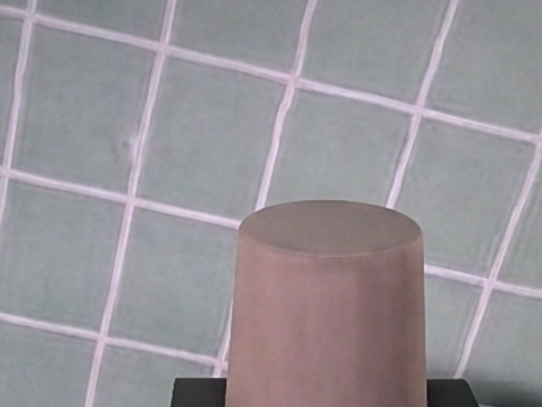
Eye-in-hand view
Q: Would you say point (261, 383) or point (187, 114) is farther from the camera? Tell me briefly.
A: Point (187, 114) is further.
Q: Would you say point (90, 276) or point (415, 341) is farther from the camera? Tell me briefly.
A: Point (90, 276) is further.
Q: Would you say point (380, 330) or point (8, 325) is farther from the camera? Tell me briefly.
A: Point (8, 325) is further.
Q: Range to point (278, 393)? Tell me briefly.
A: It's roughly 66 mm from the lens.
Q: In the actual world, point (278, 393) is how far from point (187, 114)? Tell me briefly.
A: Around 187 mm, point to point.
